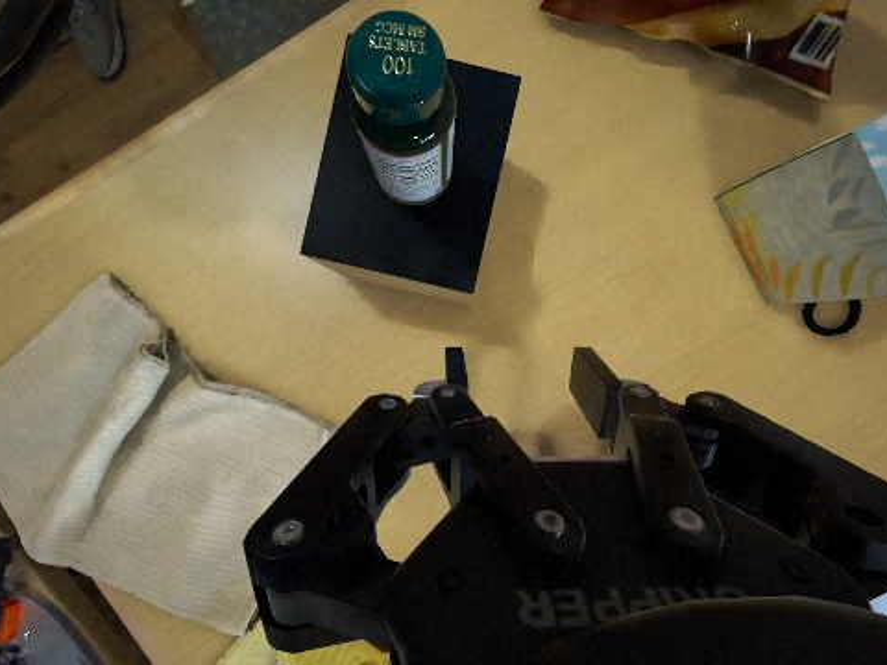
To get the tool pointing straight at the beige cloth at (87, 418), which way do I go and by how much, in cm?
left 35.8cm and down 12.6cm
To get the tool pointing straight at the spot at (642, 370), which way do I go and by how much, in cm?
right 16.2cm and down 9.6cm
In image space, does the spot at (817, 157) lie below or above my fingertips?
above
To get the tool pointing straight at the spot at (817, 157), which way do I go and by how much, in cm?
right 23.9cm and up 9.2cm
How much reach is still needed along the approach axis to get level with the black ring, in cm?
roughly 19.7cm
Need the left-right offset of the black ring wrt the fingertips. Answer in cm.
right 36.9cm
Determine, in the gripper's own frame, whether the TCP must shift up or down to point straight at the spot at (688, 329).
down
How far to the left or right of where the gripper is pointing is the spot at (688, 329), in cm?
right 20.8cm
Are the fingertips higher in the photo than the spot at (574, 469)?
yes
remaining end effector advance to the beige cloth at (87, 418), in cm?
roughly 15.7cm
